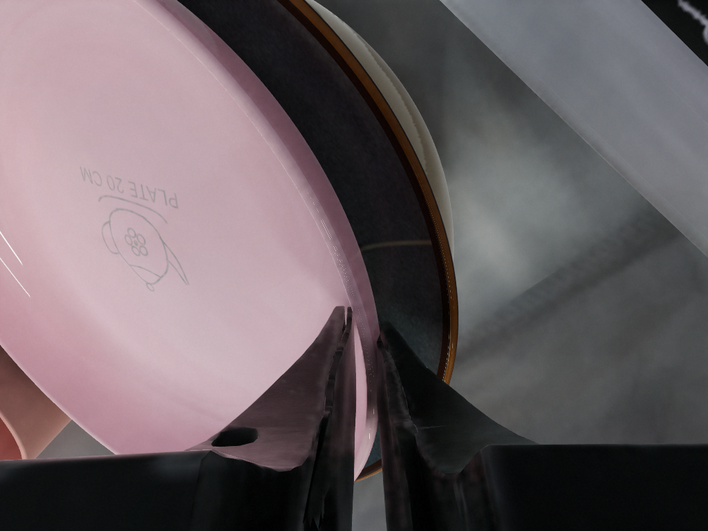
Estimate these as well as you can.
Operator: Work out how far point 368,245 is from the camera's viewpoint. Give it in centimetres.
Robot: I'd say 15.6 centimetres.
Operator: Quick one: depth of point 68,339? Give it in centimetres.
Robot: Approximately 24.4 centimetres.
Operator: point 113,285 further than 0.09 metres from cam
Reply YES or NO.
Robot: YES.
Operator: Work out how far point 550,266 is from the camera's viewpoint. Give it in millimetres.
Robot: Roughly 240 millimetres from the viewpoint.
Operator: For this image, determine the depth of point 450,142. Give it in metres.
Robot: Point 450,142 sits about 0.230 metres away.
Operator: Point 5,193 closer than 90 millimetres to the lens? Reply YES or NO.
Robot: NO.
